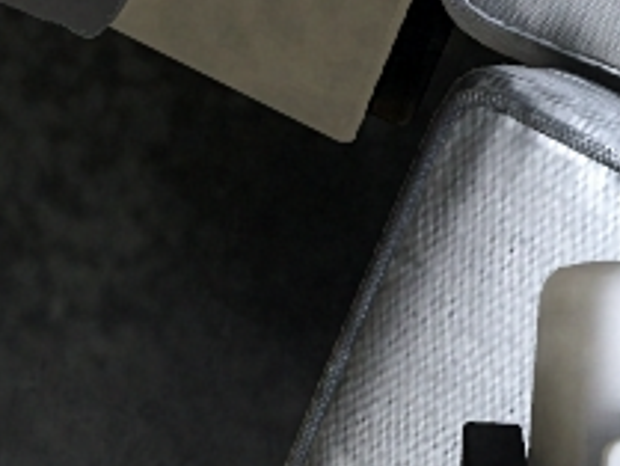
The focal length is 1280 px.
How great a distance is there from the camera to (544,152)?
0.307 meters

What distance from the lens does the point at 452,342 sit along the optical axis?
1.036 feet

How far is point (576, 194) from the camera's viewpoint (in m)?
0.303

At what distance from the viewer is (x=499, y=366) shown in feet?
1.018

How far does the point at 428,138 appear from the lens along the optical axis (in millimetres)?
316

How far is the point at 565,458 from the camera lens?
0.144 meters

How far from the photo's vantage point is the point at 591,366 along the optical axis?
0.143 meters

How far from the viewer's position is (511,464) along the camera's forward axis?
0.478ft

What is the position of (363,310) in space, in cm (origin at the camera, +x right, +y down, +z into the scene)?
(1.4, 2.0, 32.7)

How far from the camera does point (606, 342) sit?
0.465 ft
